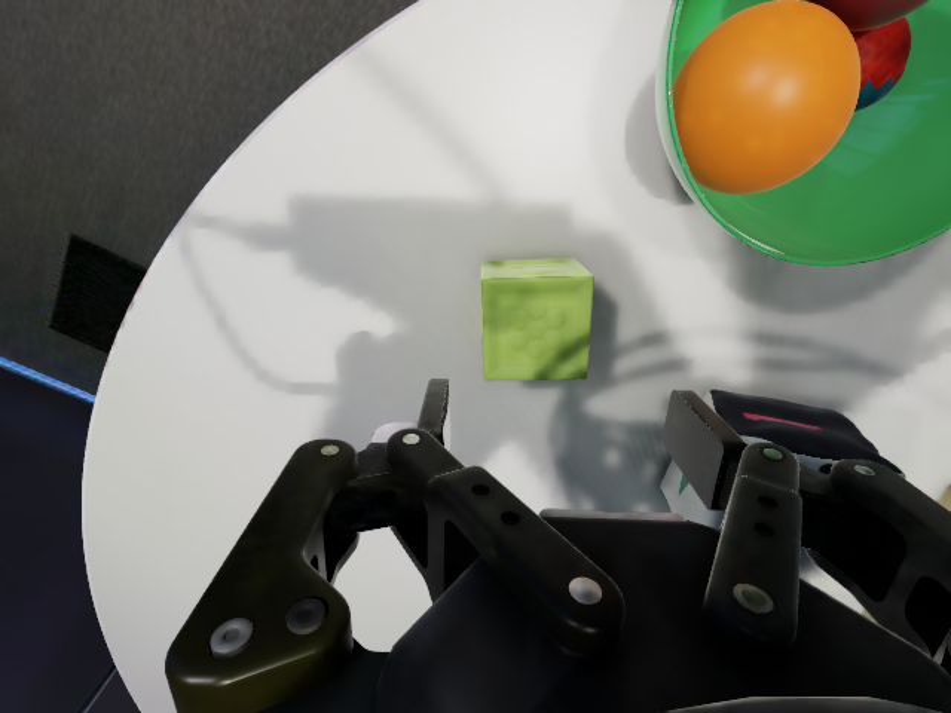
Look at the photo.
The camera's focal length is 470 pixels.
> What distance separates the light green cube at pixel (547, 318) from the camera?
The light green cube at pixel (547, 318) sits about 234mm away.
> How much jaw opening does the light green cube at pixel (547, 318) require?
Maybe 54mm.
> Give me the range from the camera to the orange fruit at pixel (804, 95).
170mm from the camera.
